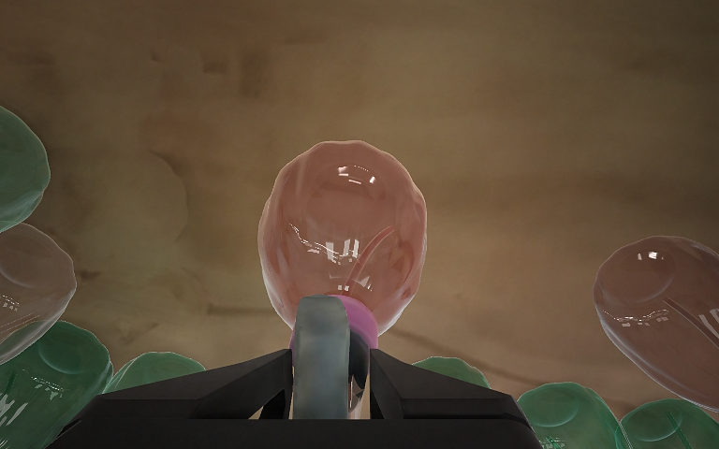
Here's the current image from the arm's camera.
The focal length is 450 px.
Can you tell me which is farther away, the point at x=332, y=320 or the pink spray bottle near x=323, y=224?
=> pink spray bottle near x=323, y=224
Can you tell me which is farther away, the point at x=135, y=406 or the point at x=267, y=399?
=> point at x=267, y=399
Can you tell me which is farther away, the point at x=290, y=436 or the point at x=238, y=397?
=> point at x=238, y=397
